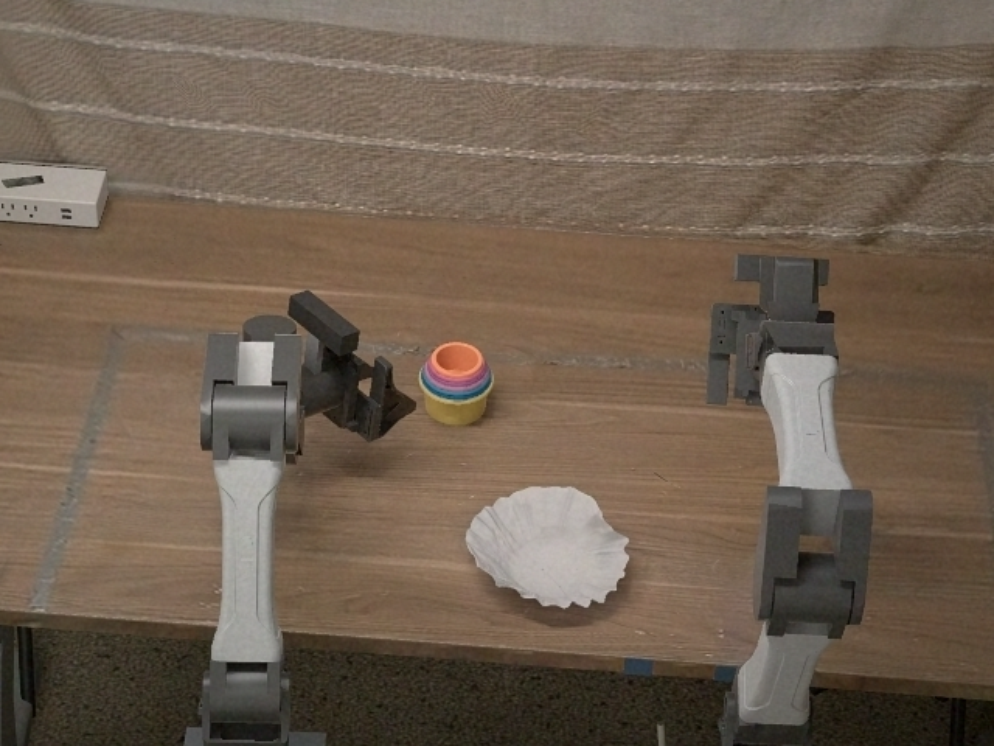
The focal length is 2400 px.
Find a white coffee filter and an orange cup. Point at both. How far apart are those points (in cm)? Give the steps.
White coffee filter: pixel (521, 530), depth ≈ 263.1 cm
Orange cup: pixel (460, 362), depth ≈ 278.4 cm
Offset in the image plane ≈ 19.7 cm
Depth offset = 278.4 - 263.1 = 15.3 cm
Distance = √(offset in the image plane² + depth offset²) = √(19.7² + 15.3²) = 24.9 cm
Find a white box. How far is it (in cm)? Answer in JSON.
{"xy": [50, 201], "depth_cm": 300.3}
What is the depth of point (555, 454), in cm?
274.5
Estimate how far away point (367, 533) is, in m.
2.634
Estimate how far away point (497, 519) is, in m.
2.629
